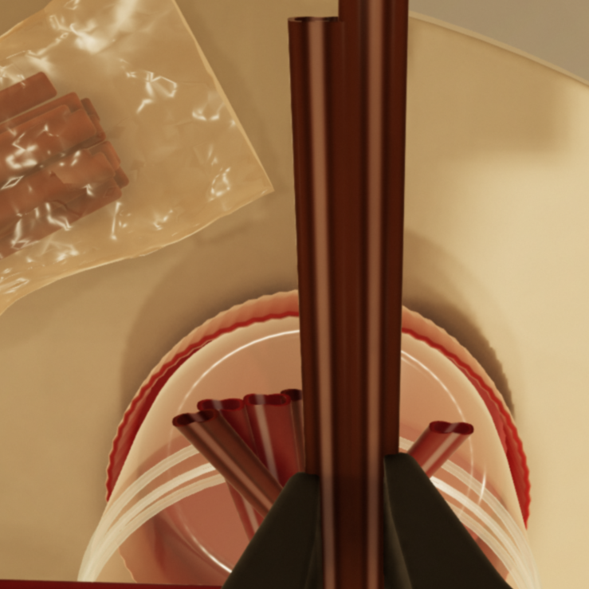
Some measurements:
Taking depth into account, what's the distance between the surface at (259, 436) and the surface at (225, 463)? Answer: 0.6 cm
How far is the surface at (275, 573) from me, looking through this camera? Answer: 8.6 cm
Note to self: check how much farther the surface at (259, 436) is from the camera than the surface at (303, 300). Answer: 3.6 cm
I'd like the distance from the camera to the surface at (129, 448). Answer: 22.2 cm
